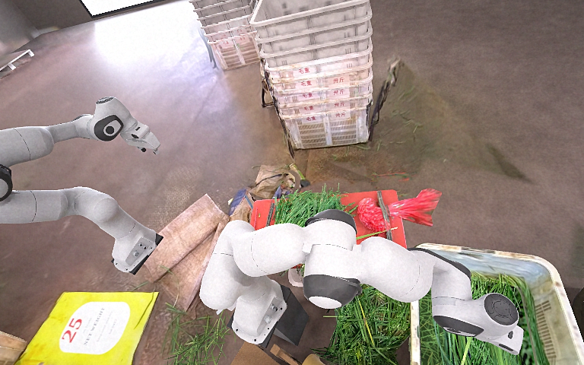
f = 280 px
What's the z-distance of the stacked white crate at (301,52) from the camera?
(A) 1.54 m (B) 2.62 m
(A) 1.54 m
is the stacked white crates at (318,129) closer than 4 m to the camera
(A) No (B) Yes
(B) Yes
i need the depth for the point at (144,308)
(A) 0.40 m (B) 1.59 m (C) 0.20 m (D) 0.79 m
(B) 1.59 m
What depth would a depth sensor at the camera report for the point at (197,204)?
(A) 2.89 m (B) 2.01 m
(B) 2.01 m
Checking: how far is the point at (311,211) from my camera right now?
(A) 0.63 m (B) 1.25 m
(B) 1.25 m
